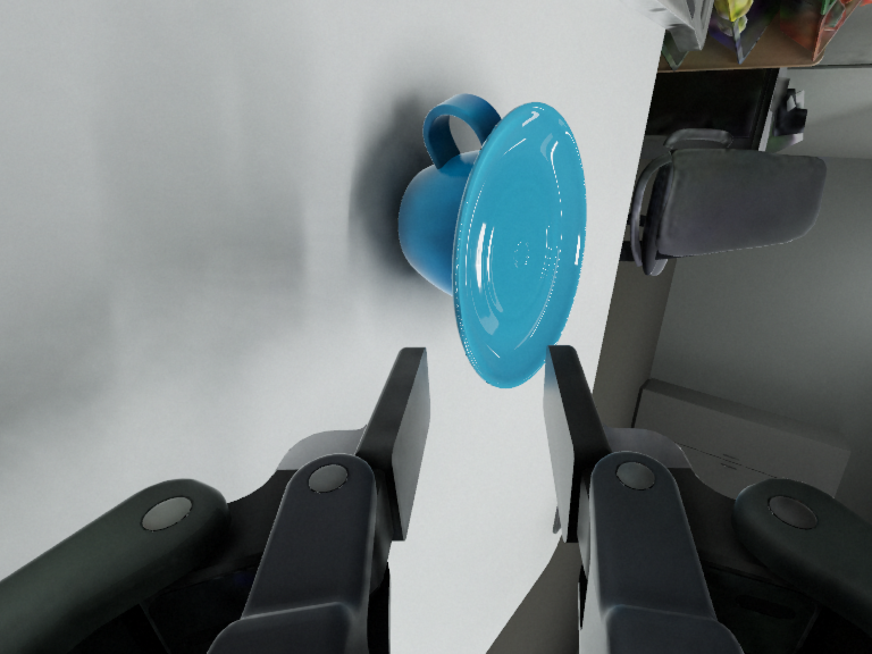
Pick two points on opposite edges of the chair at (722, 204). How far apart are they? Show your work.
Physical span ≈ 33.1 cm
Opposite edges: (722, 149), (722, 251)
Span in pixels = 251 - 149 = 102 px
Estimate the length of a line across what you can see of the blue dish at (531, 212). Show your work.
Physical span ≈ 9.5 cm
Opposite edges: (501, 388), (537, 102)
Span in pixels = sqrt((537 - 501)^2 + (388 - 102)^2) = 288 px
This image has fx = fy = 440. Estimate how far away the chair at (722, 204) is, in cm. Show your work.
Depth = focal length * physical span / span in pixels = 440 * 33.1 / 102 = 142.8 cm
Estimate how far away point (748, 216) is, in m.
1.422
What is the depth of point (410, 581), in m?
0.236
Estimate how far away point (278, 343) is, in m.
0.134
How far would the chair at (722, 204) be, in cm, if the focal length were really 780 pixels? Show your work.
Depth = focal length * physical span / span in pixels = 780 * 33.1 / 102 = 253.1 cm
